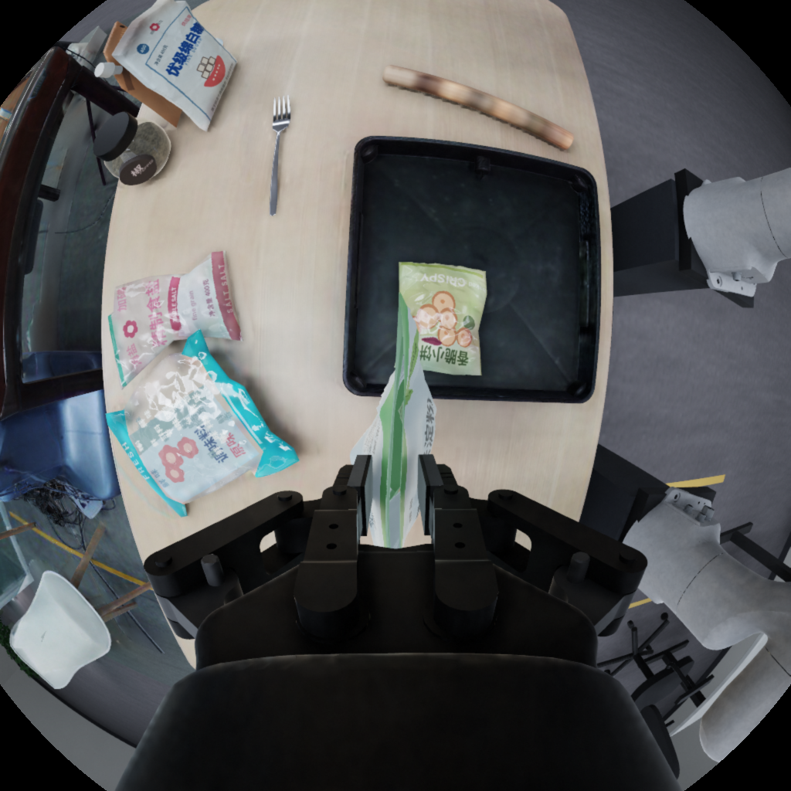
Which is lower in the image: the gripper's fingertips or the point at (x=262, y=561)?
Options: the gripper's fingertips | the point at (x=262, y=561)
the point at (x=262, y=561)
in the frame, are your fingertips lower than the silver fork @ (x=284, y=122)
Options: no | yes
yes
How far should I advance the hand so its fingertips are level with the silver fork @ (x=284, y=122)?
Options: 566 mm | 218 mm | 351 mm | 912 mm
218 mm
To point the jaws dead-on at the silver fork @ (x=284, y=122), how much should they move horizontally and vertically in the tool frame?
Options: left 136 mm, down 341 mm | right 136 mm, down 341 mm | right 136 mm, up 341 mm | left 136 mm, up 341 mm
left 136 mm, up 341 mm
